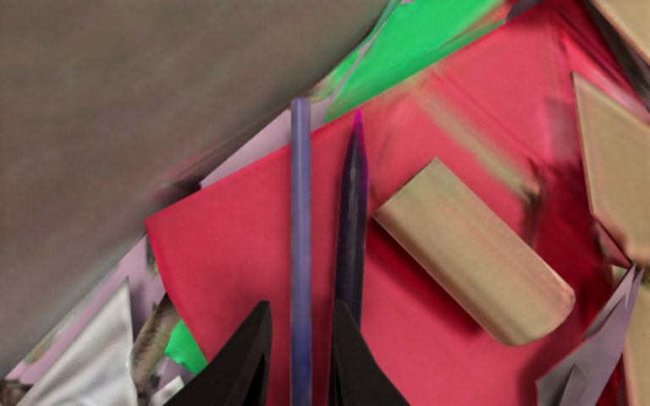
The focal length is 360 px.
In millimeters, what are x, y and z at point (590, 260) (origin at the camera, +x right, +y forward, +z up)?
(120, 163, -26)

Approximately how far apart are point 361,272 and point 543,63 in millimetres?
137

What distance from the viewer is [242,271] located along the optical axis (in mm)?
149

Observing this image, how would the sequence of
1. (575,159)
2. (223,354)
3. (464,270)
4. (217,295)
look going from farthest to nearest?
(575,159) → (217,295) → (464,270) → (223,354)

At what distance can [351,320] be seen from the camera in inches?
3.80

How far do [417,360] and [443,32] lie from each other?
0.505ft

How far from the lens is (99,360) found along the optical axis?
0.145m

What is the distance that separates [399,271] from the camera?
15.7 cm

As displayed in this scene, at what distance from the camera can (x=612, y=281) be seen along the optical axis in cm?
15.2

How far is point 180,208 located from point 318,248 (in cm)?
5.8

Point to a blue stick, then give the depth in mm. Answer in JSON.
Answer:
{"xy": [302, 252], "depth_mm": 137}

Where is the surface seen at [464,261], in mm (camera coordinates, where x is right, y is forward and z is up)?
(48, 125, -20)

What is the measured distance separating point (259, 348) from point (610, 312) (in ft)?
0.445

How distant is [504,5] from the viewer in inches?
7.30

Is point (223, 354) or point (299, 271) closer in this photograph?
point (223, 354)

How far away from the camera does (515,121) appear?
0.555ft

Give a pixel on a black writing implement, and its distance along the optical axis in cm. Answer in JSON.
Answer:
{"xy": [354, 206], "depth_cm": 13.7}

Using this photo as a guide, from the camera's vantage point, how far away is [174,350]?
0.500 feet

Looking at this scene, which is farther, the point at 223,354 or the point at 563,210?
the point at 563,210

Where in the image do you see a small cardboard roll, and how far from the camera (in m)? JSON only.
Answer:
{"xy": [515, 278], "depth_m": 0.123}
